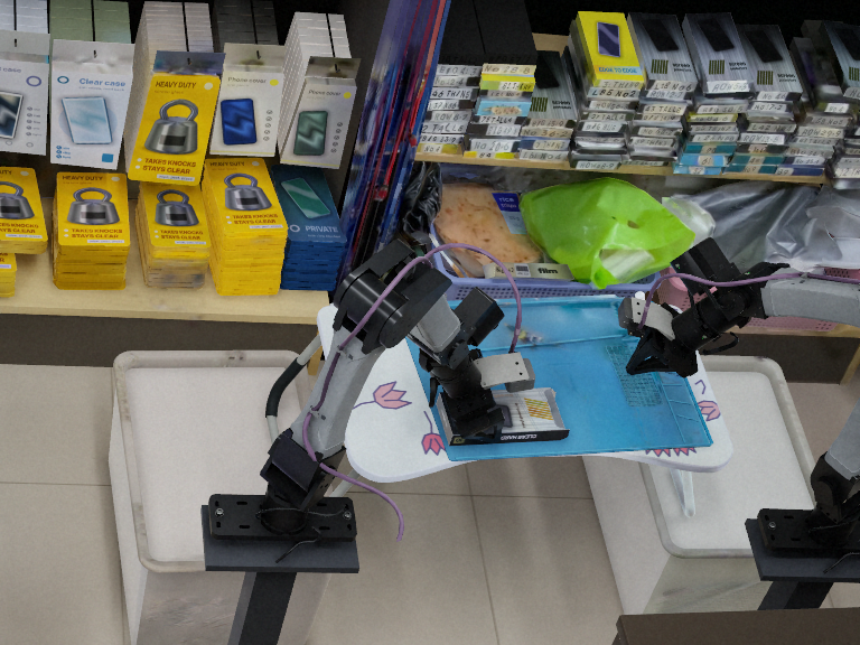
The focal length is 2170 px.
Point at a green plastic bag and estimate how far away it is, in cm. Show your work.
Pixel: (626, 240)
Opposite edges: (536, 246), (676, 216)
Span in pixels = sqrt((676 - 536)^2 + (246 - 216)^2) = 143 px
True span ≈ 24.5 cm
Distance from the camera = focal length * true span / span in pixels = 2170 * 24.5 / 143 = 371.8 cm
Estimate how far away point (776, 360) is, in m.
4.00
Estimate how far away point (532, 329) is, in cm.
334.7
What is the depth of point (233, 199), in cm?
362.7
